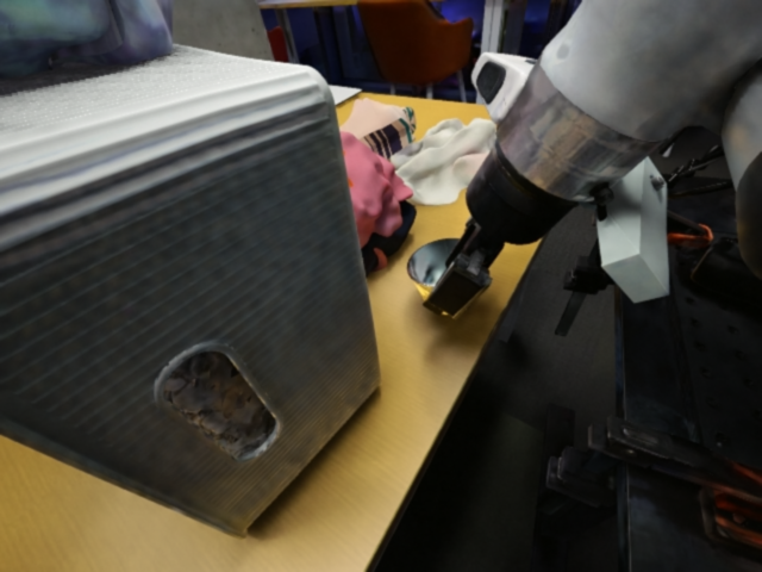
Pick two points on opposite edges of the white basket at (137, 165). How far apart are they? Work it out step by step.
Physical span ≈ 26.0 cm
Edge pixels: (191, 46), (191, 518)
Apparent span = 518 - 46 = 472 px
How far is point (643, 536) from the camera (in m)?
0.210
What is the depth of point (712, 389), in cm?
25.2
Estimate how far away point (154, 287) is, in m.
0.124
